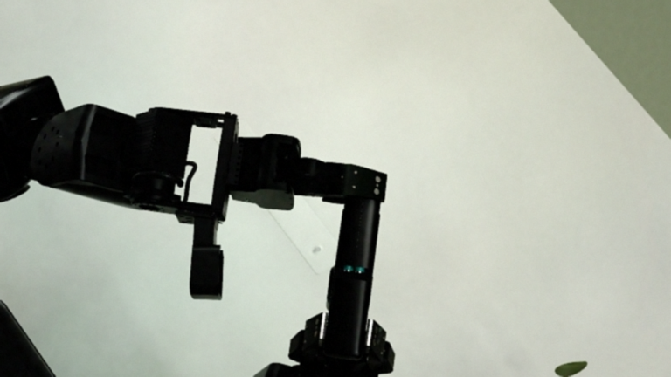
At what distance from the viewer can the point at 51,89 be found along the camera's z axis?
4.118 ft

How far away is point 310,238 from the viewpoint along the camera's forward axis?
67.34 inches

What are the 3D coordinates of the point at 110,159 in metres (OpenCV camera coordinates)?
(-0.219, -0.028, 1.037)

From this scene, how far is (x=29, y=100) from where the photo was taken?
48.62 inches

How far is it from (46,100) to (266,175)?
1.275ft

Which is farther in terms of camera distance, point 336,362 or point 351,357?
point 336,362

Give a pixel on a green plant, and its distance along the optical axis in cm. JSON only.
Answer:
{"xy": [575, 368], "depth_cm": 152.7}

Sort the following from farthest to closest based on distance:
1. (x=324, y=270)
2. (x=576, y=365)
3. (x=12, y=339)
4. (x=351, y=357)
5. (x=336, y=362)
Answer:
(x=324, y=270), (x=576, y=365), (x=336, y=362), (x=351, y=357), (x=12, y=339)

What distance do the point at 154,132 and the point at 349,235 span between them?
0.21 m

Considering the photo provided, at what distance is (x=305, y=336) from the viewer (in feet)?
3.34

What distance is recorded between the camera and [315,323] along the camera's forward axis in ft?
3.29

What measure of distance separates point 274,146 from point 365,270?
14.6 cm

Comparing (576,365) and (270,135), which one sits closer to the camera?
(270,135)

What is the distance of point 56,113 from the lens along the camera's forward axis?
1257 millimetres

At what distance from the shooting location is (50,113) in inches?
48.77

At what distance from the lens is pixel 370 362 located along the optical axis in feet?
3.33

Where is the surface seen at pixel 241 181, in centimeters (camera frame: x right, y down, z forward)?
(-9.0, -0.7, 101.7)

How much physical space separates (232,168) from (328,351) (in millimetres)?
195
